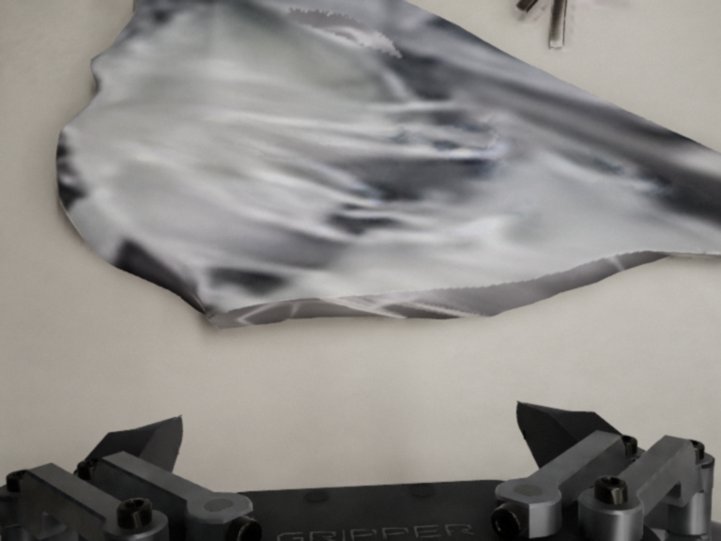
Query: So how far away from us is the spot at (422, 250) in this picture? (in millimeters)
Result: Approx. 355 millimeters.
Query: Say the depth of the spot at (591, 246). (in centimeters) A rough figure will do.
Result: Approx. 37 centimeters.
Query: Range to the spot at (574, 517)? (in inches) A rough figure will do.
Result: Approx. 5 inches.
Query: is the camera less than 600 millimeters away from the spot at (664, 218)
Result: Yes.
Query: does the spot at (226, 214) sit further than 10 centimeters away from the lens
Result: Yes.
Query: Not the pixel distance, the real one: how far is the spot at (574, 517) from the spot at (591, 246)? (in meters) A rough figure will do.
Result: Approx. 0.27 meters.
